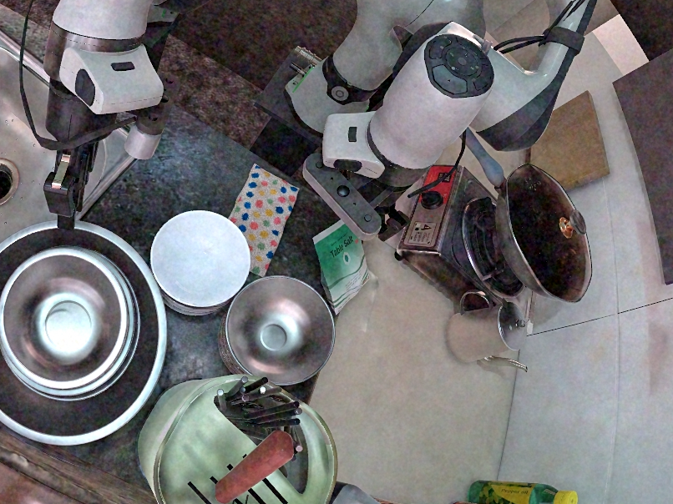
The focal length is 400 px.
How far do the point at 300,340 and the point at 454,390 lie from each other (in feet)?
1.424

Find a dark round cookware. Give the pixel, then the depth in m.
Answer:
(548, 237), 0.745 m

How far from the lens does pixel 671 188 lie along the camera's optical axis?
770 millimetres

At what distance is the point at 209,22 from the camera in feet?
5.971

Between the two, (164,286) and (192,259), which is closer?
(164,286)

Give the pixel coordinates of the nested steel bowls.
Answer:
[81, 299]

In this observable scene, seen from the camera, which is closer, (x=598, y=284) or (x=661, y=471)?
(x=661, y=471)

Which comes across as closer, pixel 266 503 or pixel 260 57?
pixel 266 503

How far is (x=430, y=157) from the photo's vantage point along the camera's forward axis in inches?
16.26

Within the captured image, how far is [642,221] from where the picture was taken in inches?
33.01

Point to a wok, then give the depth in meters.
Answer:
[516,261], 0.748 meters

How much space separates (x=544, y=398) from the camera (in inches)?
33.04

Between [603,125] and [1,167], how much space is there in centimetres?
171.1

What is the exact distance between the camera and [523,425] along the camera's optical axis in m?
0.846

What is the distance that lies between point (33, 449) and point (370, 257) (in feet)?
2.230

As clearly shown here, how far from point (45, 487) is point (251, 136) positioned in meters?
1.632

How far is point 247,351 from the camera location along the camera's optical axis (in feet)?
1.806

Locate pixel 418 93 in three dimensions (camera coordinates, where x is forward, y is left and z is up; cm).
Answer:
(33.1, -7.1, 14.0)

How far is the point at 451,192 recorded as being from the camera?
887 mm

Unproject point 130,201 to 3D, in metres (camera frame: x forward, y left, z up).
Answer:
(0.596, 0.335, 0.085)
